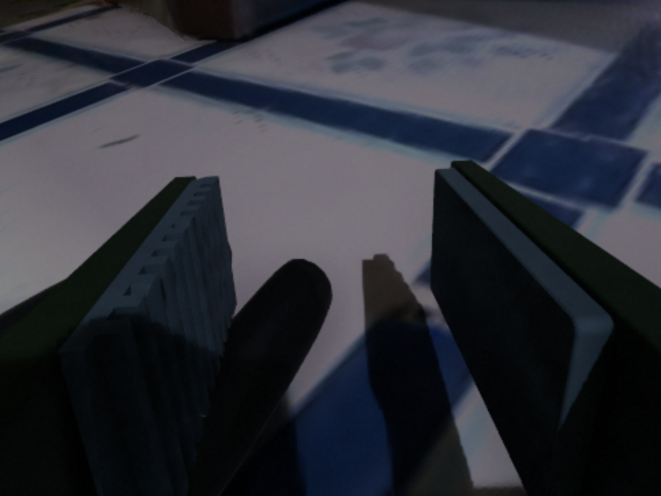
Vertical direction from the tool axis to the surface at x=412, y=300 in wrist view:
down
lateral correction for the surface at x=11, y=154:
left 13 cm
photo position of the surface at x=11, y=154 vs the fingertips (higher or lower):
higher
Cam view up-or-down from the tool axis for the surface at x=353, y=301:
down
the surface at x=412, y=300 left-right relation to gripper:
right
